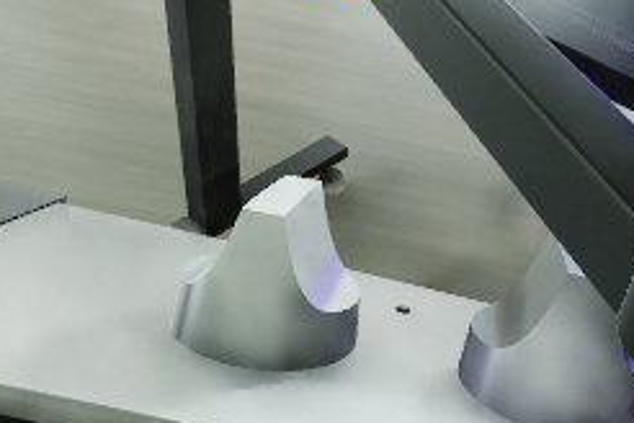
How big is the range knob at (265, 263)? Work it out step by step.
Physical size ~ 4.3 cm
Edges: (265, 191), (265, 371)
Size in pixels = 371 - 191 = 180 px
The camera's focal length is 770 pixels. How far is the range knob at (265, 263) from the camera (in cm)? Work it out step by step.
Depth = focal length * physical size / size in pixels = 770 * 4.3 / 180 = 18.4 cm
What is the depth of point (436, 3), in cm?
17.8
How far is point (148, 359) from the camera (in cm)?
18.0
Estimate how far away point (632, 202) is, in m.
0.128
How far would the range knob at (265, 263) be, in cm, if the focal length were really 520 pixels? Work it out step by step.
Depth = focal length * physical size / size in pixels = 520 * 4.3 / 180 = 12.4 cm
